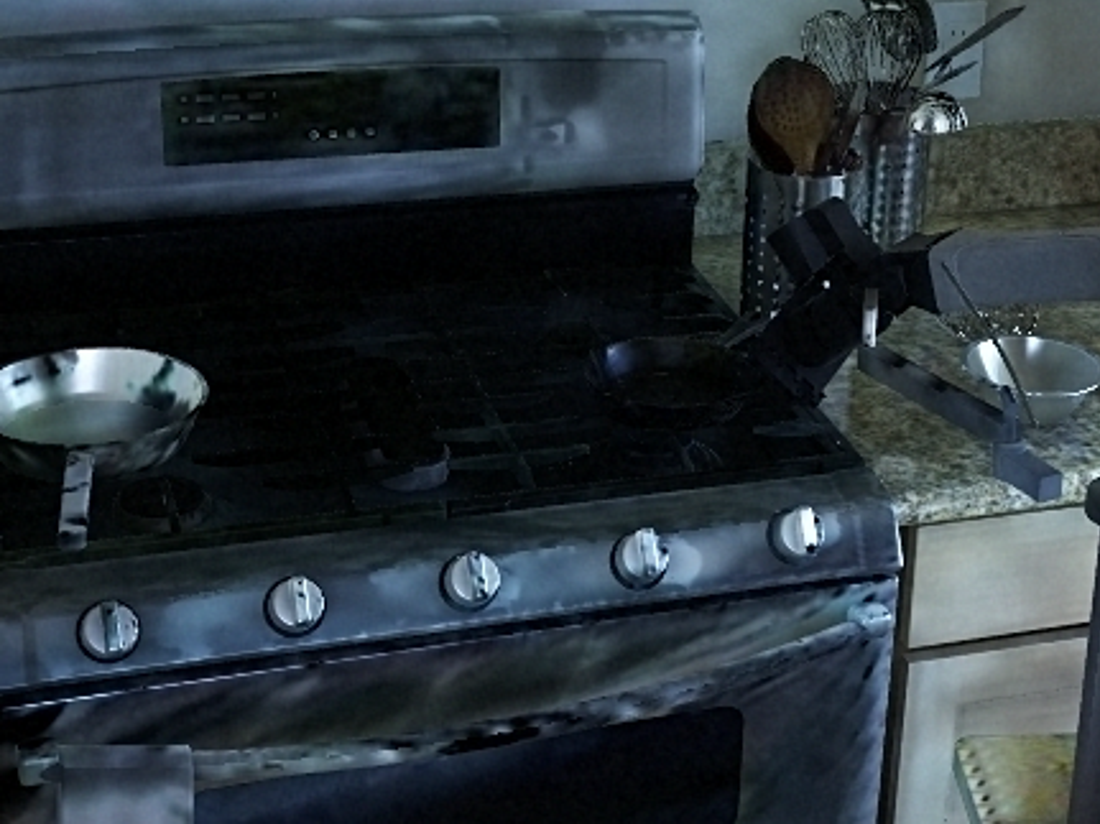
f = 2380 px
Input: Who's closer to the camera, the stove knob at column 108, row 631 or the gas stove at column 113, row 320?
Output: the stove knob
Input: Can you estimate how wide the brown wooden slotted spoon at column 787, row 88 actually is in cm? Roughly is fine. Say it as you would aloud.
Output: eight centimetres
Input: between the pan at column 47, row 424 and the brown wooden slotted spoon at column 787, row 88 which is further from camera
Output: the brown wooden slotted spoon
